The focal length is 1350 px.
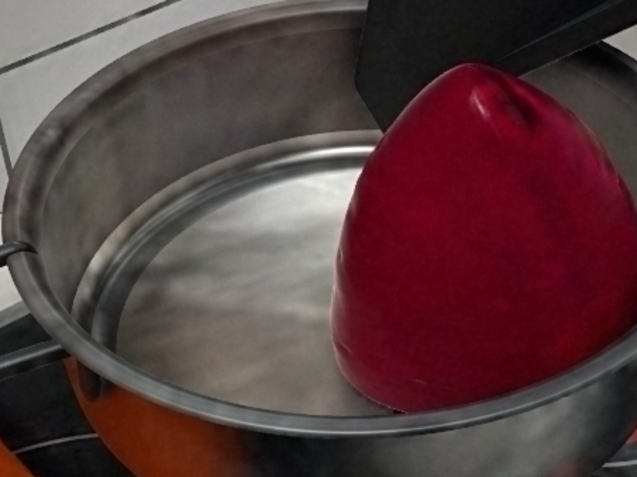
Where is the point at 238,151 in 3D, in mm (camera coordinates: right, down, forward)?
(-14, -15, 236)

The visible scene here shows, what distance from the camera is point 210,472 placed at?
0.168 m

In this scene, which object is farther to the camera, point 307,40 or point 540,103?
point 307,40

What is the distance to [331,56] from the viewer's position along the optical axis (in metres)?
0.230

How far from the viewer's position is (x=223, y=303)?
0.696ft

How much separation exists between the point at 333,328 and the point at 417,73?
0.166ft

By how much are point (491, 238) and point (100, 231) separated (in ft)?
0.241

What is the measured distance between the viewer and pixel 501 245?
170mm

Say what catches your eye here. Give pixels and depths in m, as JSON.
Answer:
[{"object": "silver metal pan", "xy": [200, 246], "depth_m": 0.223}]

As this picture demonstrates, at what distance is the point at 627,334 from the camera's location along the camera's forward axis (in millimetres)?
161

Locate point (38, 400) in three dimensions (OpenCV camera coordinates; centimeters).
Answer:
(-5.5, 3.2, 26.5)

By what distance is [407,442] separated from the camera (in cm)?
15.8

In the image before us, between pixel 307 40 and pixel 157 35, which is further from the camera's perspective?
pixel 157 35

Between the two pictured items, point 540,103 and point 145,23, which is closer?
point 540,103

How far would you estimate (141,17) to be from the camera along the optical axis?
32.4 cm

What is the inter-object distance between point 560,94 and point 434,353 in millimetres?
59

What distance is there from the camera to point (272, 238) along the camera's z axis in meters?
0.224

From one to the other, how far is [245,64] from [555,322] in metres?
0.079
